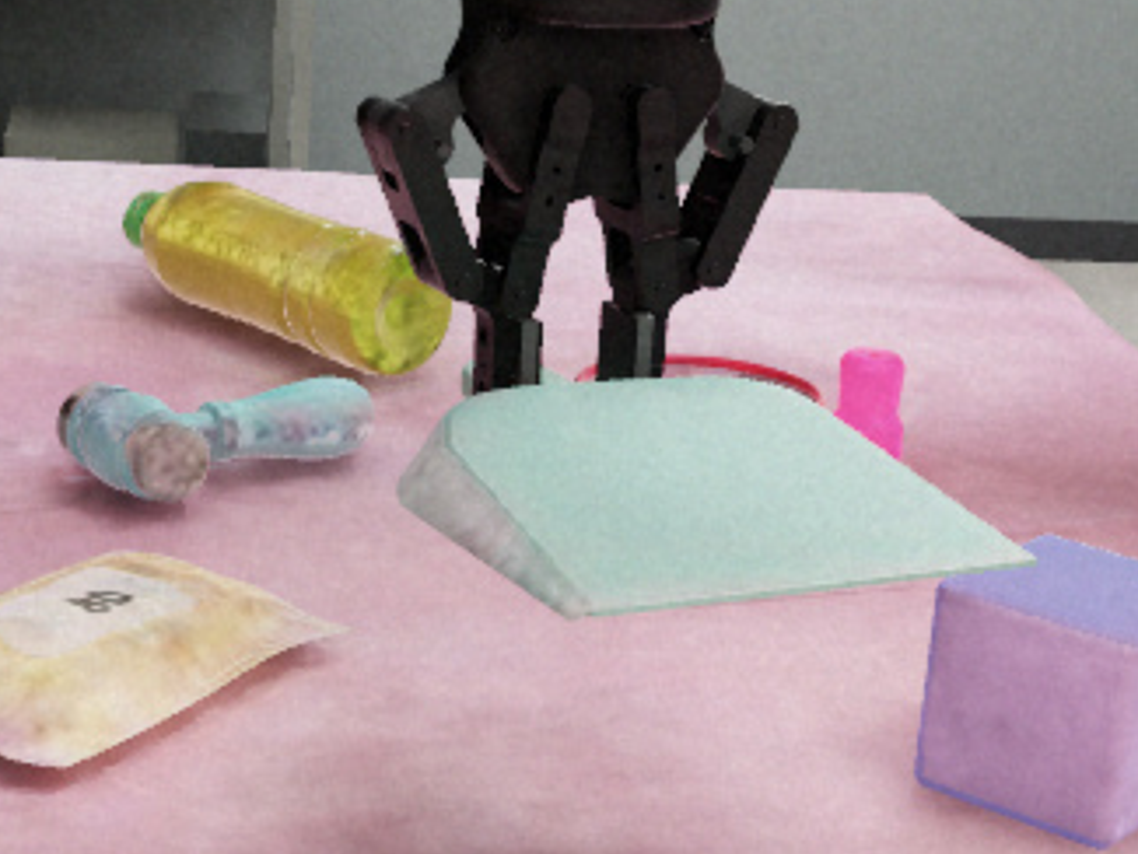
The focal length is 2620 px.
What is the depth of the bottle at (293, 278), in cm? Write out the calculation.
Actual span ≈ 5.8 cm
Endpoints: (272, 332), (318, 217)
Span in the image = √((318 − 272)² + (332 − 217)²) = 124 px
Depth = focal length × actual span / span in the image = 2620 × 5.8 / 124 = 122.5 cm
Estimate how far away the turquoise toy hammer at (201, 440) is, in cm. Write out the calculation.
Actual span ≈ 12.4 cm
Endpoints: (59, 443), (366, 438)
Span in the image = √((366 − 59)² + (443 − 438)²) = 307 px
Depth = focal length × actual span / span in the image = 2620 × 12.4 / 307 = 105.8 cm
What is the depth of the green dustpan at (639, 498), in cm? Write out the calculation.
Actual span ≈ 15.7 cm
Endpoints: (395, 483), (980, 520)
Span in the image = √((980 − 395)² + (520 − 483)²) = 586 px
Depth = focal length × actual span / span in the image = 2620 × 15.7 / 586 = 70.2 cm
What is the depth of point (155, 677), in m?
0.81
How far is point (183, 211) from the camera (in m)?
1.26
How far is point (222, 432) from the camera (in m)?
1.02
